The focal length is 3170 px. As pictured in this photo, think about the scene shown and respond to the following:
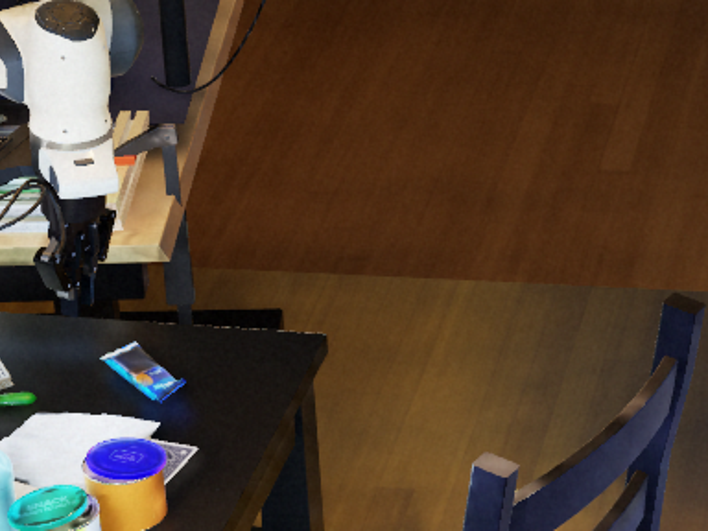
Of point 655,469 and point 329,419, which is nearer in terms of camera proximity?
point 655,469

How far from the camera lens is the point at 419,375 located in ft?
16.882

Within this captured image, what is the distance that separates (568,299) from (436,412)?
43.0 centimetres

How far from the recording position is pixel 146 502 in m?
3.333

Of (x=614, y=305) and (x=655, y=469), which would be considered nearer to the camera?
(x=655, y=469)

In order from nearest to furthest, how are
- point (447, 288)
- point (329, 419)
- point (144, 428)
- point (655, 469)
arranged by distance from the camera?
point (655, 469) < point (144, 428) < point (329, 419) < point (447, 288)

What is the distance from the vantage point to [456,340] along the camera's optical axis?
17.209 ft

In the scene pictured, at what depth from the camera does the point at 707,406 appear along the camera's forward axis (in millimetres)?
5001

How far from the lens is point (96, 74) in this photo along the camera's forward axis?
10.868 ft

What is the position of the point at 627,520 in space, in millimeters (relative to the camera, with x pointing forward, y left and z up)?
(3159, -273, -255)

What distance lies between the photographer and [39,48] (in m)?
3.298

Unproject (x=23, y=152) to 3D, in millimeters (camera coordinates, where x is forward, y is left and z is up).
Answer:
(3412, 357, 122)

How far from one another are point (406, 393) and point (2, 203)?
4.383 feet

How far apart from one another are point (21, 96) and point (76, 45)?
0.350 ft

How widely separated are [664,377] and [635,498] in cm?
14.6

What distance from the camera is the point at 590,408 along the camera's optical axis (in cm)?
501.7

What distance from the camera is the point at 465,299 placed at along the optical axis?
5372 millimetres

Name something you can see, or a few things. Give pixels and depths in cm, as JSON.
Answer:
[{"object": "chair", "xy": [648, 413], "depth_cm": 305.7}, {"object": "blue snack packet", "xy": [152, 375], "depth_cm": 362.0}]
